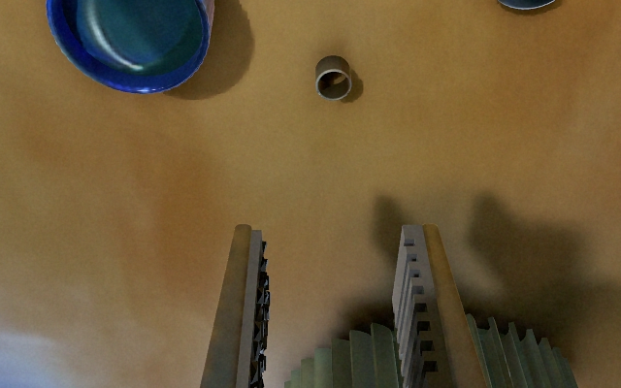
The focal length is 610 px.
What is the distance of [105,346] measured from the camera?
0.283m

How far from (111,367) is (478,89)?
0.216 m

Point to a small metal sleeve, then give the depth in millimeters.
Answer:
(341, 65), 180 millimeters

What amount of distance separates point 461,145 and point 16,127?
14.9 centimetres

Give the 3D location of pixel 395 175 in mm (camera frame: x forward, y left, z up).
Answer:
(215, -30, 7)

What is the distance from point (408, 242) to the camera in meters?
0.122

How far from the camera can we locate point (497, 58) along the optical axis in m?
0.185

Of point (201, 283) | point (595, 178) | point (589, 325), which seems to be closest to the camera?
point (595, 178)

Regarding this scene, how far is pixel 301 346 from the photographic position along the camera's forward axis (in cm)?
28.4

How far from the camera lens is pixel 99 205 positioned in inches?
8.82

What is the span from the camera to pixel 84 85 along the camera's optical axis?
0.191m

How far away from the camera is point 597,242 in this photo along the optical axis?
0.783 ft

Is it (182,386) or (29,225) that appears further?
(182,386)

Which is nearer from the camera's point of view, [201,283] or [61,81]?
[61,81]

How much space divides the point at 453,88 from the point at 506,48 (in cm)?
2.0

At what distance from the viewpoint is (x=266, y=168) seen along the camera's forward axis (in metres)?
0.213

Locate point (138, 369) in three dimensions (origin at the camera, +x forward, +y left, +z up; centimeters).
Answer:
(29.6, 8.4, -8.5)

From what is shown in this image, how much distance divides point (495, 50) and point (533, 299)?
125 mm
